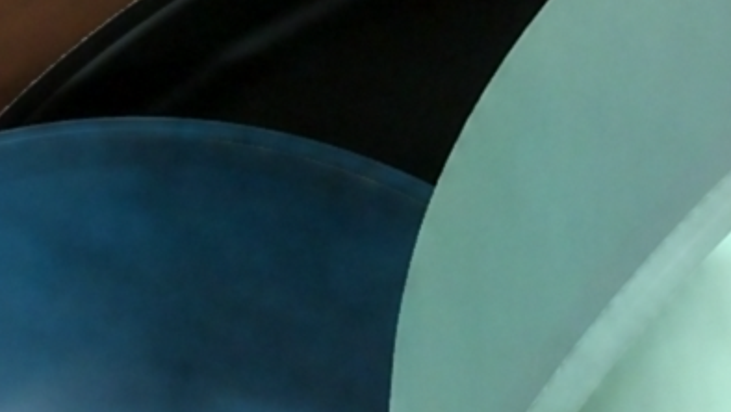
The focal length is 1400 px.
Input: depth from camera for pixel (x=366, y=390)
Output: 24 centimeters
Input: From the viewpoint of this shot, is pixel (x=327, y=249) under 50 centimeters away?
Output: Yes
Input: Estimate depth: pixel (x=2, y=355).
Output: 25 centimeters
